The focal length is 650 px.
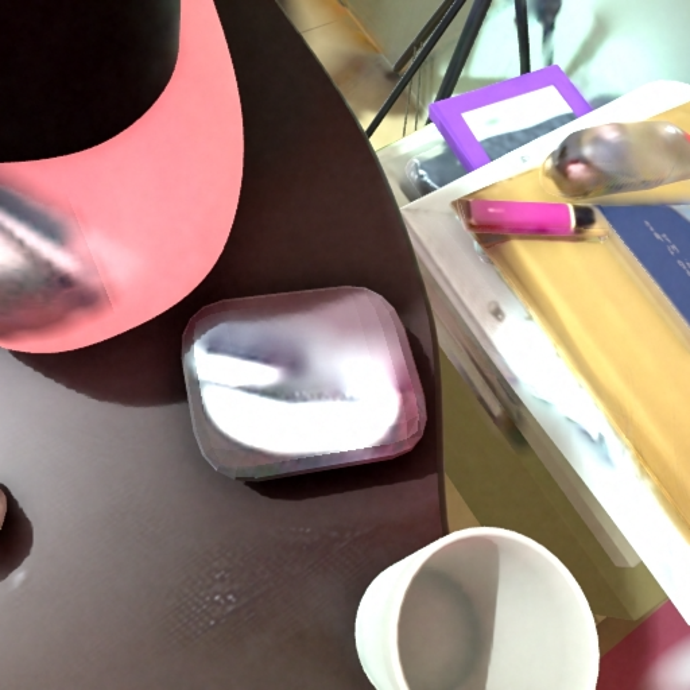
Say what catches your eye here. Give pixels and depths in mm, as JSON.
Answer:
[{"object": "rounded case", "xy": [276, 372], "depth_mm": 167}, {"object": "pink lighter", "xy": [503, 210], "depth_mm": 566}]

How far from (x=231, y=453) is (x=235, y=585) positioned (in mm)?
36

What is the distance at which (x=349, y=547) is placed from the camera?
174 millimetres

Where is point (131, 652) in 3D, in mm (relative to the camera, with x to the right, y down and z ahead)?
(-52, 75, 157)

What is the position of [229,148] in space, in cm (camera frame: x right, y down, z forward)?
(-2.9, -5.0, 16.6)

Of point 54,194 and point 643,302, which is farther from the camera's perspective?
point 643,302

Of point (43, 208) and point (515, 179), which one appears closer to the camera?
point (43, 208)

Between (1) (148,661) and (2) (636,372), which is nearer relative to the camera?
(1) (148,661)

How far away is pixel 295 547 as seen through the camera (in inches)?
6.77

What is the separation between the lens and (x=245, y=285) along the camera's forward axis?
0.653 ft

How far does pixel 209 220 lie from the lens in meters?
0.159

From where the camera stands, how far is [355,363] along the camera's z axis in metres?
0.171

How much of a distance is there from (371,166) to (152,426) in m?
0.114

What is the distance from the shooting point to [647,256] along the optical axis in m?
0.574

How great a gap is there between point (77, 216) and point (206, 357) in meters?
0.048

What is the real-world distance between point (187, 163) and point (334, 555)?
0.106 metres

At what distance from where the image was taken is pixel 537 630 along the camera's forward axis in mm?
136

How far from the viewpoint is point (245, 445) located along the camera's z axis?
0.159m
